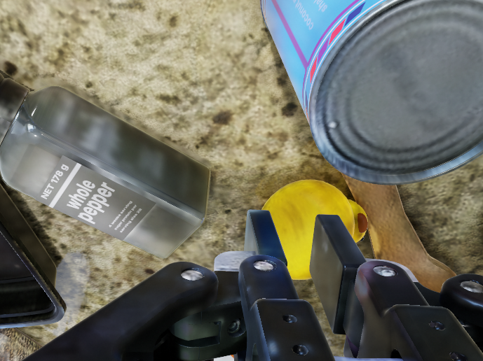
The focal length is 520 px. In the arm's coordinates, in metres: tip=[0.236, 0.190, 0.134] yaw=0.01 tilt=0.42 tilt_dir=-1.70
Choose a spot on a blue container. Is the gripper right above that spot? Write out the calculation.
Blue container: at (386, 52)
Spot straight below the gripper: (279, 48)
Gap right in the image ≈ 0.025 m
Gap up in the image ≈ 0.047 m
Image right, in the arm's axes = (cos(yaw), sin(yaw)) = (cos(0.01), sin(0.01)) = (1.000, 0.010)
Image up, in the arm's axes = (-sin(yaw), cos(yaw)) = (-0.010, 1.000)
Move = gap right × image right + gap up × image up = 0.025 × (1.000, 0.010) + 0.047 × (-0.010, 1.000) = (0.025, 0.047) m
Goal = tip + move = (0.236, 0.190) + (0.025, 0.047) = (0.261, 0.237) m
Length of the move = √(0.025² + 0.047²) = 0.053 m
Lined up (within 0.02 m)? 0.053 ≥ 0.02, so no
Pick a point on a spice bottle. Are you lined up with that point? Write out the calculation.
Spice bottle: at (99, 172)
Spot straight below the gripper: (279, 48)
Gap right in the image ≈ -0.094 m
Gap up in the image ≈ -0.070 m
Image right, in the arm's axes = (cos(yaw), sin(yaw)) = (cos(0.01), sin(0.01)) = (1.000, 0.010)
Image up, in the arm's axes = (-sin(yaw), cos(yaw)) = (-0.010, 1.000)
Move = gap right × image right + gap up × image up = -0.094 × (1.000, 0.010) + (-0.070) × (-0.010, 1.000) = (-0.093, -0.071) m
Goal = tip + move = (0.236, 0.190) + (-0.093, -0.071) = (0.143, 0.119) m
Length of the move = √((-0.093)² + (-0.071)²) = 0.117 m
Lined up (within 0.02 m)? 0.117 ≥ 0.02, so no
